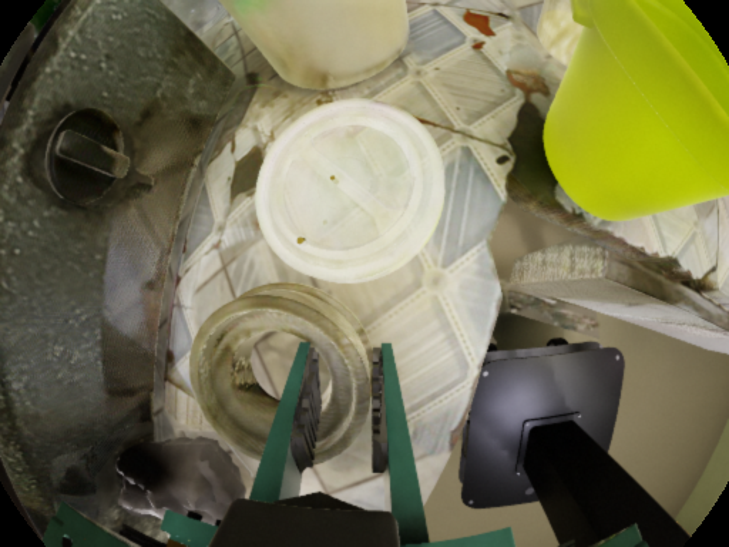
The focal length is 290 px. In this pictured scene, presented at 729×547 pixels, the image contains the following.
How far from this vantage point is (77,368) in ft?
0.38

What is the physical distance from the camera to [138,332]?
0.17 m

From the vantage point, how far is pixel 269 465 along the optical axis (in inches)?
2.51

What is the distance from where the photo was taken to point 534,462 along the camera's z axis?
0.51 meters

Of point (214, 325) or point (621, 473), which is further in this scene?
point (621, 473)

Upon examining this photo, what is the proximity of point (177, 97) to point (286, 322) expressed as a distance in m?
0.18

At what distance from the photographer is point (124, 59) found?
0.307 feet

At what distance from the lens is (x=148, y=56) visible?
108 millimetres

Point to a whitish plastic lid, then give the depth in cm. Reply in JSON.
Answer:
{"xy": [311, 193], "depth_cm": 18.2}

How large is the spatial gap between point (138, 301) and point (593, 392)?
921mm

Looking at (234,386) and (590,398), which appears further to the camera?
(590,398)

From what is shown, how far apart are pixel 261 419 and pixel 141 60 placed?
220 millimetres

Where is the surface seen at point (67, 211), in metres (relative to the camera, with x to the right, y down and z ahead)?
(-0.166, -0.035, 0.098)

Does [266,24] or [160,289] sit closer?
[266,24]

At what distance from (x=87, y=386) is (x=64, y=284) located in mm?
77

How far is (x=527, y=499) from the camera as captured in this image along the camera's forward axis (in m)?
0.57

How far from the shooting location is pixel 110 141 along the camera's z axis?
10.3 cm

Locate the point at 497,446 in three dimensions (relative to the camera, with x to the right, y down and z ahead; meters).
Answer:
(0.349, 0.453, 0.608)
